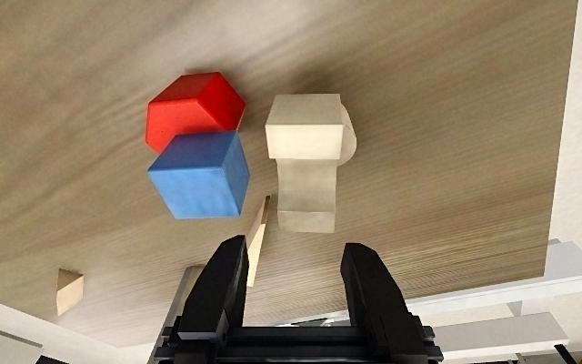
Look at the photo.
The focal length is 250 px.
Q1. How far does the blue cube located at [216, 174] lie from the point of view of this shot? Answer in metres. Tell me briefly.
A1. It's about 0.095 m away.

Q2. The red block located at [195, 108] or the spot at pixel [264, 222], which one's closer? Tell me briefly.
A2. The red block located at [195, 108], it seems.

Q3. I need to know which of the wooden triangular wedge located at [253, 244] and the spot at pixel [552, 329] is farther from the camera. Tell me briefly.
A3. Looks like the spot at pixel [552, 329].

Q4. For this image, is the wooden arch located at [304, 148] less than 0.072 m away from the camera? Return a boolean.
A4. False

